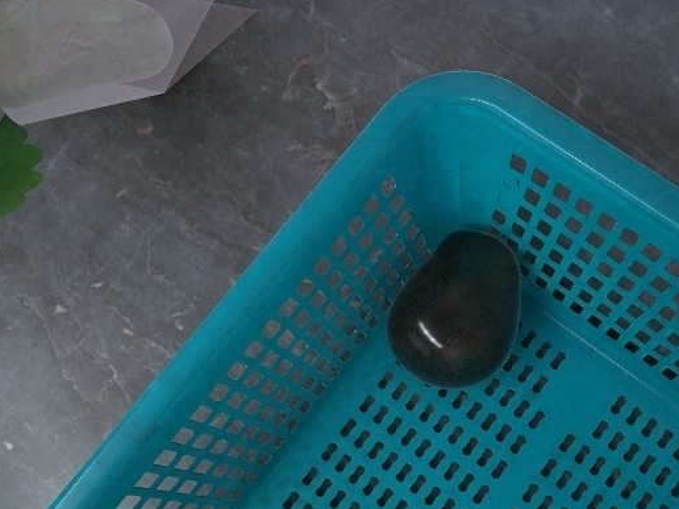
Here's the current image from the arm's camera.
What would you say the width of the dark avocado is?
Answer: About 5.6 cm.
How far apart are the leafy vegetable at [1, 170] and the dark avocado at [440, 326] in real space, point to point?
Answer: About 18.8 cm.
